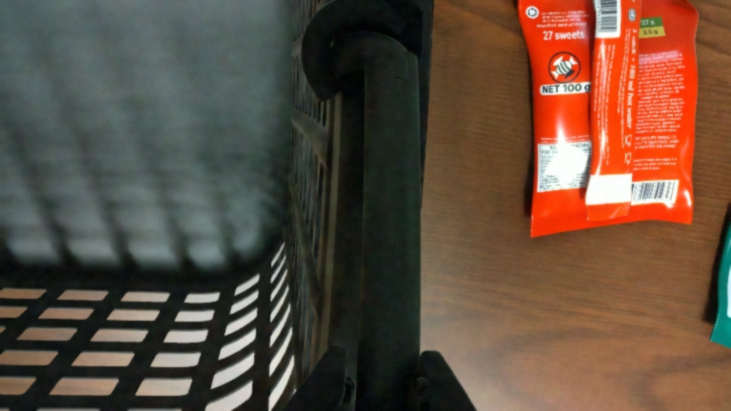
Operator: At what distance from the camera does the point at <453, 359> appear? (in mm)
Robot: 424 millimeters
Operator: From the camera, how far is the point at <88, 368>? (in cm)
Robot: 27.1 centimeters
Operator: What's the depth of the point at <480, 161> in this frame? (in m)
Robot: 0.399 meters
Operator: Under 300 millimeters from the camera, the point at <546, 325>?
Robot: Nope
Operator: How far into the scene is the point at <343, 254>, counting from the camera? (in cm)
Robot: 12.4 centimeters
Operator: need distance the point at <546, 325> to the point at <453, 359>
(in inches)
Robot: 2.8 inches
